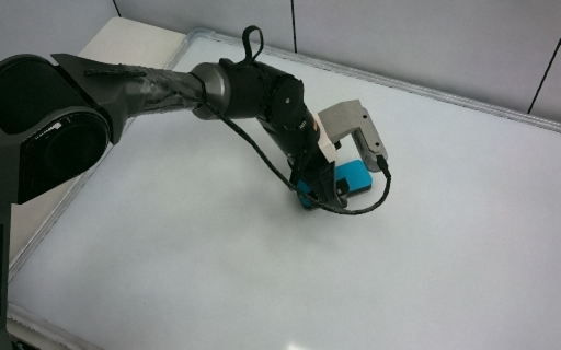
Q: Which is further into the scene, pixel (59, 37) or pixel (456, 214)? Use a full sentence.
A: When pixel (59, 37) and pixel (456, 214) are compared by camera distance, the farther is pixel (59, 37).
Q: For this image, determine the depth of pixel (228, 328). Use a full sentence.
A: The z-distance from the camera to pixel (228, 328) is 0.711 meters.
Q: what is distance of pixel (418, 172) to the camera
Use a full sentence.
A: From the viewpoint of this photo, pixel (418, 172) is 0.820 meters away.
